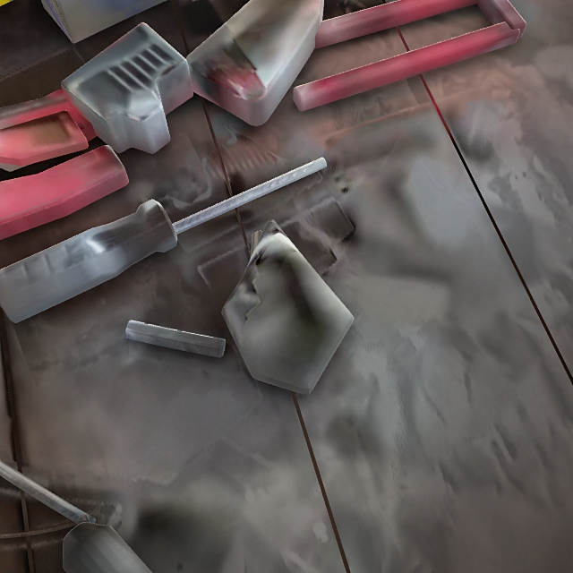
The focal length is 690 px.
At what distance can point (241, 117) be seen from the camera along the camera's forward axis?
0.490 meters

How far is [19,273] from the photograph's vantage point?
40.1 centimetres

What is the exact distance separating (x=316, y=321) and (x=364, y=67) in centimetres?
20.9

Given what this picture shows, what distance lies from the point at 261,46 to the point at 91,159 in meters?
0.146

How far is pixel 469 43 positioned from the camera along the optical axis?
0.510m

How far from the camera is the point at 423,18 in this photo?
539mm

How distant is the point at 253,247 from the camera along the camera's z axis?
436 mm

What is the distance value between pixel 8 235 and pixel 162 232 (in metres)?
0.109

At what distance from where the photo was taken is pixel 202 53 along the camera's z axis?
19.15 inches

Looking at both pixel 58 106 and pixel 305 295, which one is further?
pixel 58 106

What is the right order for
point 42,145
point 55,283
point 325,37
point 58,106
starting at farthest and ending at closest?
point 325,37, point 58,106, point 42,145, point 55,283

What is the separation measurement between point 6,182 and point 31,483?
197mm

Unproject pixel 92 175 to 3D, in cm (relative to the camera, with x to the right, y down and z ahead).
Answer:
(-12.8, -7.4, 45.3)

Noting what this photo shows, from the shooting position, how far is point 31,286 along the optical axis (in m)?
0.401

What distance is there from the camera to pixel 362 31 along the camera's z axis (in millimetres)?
526

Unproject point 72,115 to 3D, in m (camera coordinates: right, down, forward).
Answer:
(-0.149, -0.119, 0.477)

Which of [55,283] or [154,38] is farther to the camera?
[154,38]
